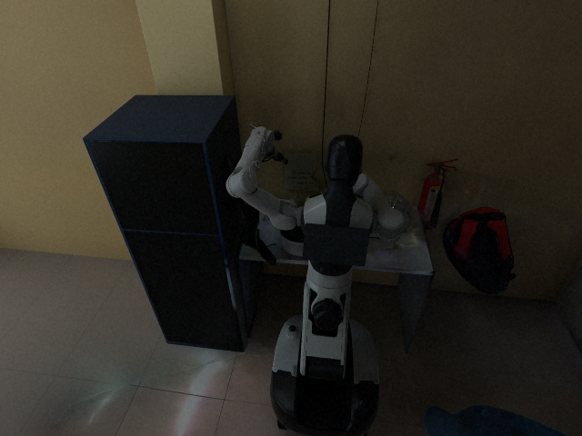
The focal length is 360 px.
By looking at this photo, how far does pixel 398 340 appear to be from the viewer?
2.624m

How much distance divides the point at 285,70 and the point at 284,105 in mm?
208

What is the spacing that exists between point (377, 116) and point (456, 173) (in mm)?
639

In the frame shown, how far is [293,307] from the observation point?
9.359 feet

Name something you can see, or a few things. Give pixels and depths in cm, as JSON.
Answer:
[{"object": "paper note", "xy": [296, 179], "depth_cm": 251.1}]

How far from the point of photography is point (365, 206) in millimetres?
1608

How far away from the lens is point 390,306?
2.858 m

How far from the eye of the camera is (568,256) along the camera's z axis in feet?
8.603

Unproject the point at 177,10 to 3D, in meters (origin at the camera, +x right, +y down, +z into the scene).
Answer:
(-0.550, -1.007, 1.723)

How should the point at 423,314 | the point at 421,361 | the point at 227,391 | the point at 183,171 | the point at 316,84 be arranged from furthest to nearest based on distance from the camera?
the point at 423,314 → the point at 421,361 → the point at 227,391 → the point at 316,84 → the point at 183,171

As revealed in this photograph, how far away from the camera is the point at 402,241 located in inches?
87.55

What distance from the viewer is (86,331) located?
2.673 meters

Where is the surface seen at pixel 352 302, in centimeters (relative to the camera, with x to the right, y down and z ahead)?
(48.3, 66.7, 289.4)

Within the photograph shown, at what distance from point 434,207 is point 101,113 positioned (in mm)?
2275

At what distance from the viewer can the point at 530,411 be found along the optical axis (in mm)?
2246

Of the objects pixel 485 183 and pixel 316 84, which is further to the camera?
pixel 485 183

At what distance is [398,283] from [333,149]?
5.814ft

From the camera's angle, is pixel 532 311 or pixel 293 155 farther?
pixel 532 311
